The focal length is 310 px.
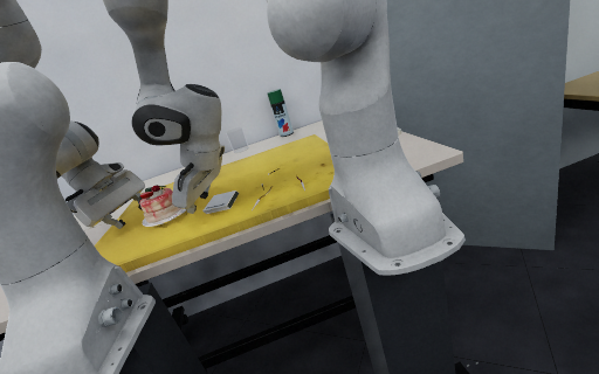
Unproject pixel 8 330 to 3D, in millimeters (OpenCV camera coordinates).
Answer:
(-368, 181, 386)

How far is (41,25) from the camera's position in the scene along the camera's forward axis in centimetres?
109.5

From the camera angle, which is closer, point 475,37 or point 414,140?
point 414,140

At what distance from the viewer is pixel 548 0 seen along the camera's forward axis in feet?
3.25

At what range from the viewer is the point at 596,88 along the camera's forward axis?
135.8 cm

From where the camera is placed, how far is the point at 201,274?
158.0cm

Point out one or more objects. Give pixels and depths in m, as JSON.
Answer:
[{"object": "cake", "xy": [156, 199], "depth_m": 0.758}, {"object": "spray can", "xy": [284, 126], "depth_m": 1.332}, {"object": "white matchbox", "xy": [226, 201], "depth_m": 0.765}]

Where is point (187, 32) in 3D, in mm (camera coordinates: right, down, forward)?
(-441, -612, 1206)

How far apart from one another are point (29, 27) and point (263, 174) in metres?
0.59

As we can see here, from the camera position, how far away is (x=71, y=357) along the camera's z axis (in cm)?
36.9

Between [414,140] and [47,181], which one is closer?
[47,181]

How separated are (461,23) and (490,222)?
87.7 centimetres

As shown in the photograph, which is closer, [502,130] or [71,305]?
[71,305]

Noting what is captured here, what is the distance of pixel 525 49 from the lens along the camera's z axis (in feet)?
3.52

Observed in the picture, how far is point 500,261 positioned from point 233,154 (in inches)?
50.91

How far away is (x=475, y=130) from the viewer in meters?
1.27

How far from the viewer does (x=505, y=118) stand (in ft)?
3.94

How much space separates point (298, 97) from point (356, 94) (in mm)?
1013
